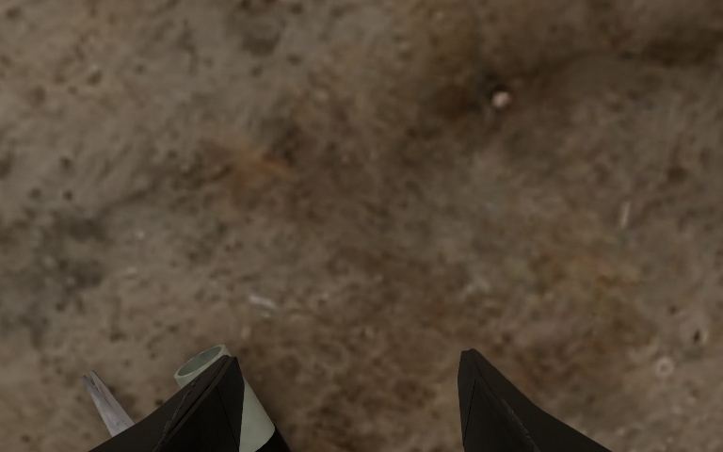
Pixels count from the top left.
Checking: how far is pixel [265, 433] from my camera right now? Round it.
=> about 23 cm
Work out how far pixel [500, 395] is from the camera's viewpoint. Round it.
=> about 12 cm
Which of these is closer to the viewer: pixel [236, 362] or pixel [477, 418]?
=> pixel [477, 418]
